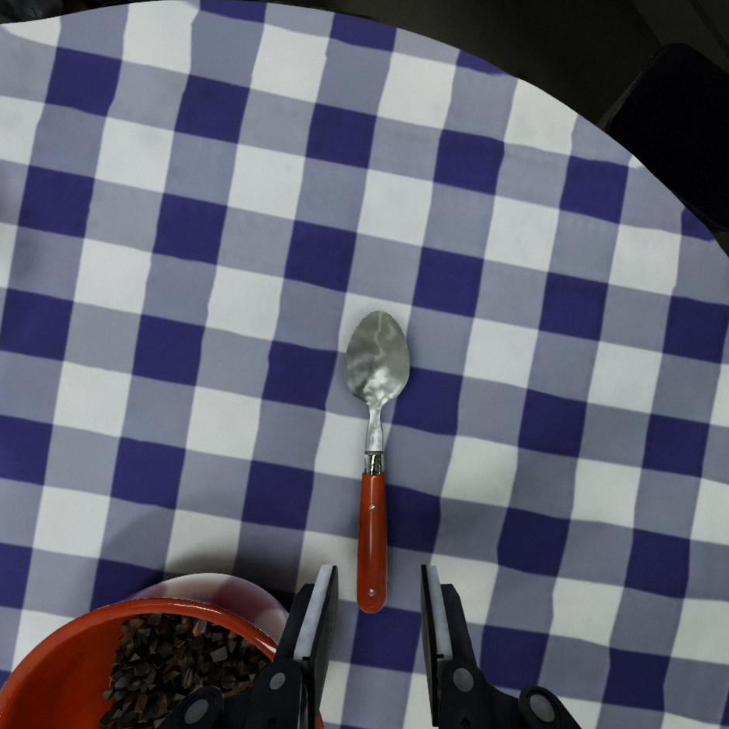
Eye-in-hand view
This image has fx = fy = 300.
The forward distance from the fingertips along the gripper's pointing direction to the red handled utensil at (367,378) is 7.2 cm.
The planar move that aligns the end effector with the red handled utensil is 1.1 cm left and 7.4 cm up.
The surface at (402,521) sits 8.0 cm from the gripper's fingertips.
The distance from the fingertips to the surface at (360,121) is 25.8 cm.
The distance from the fingertips to the surface at (7,454) is 25.7 cm.
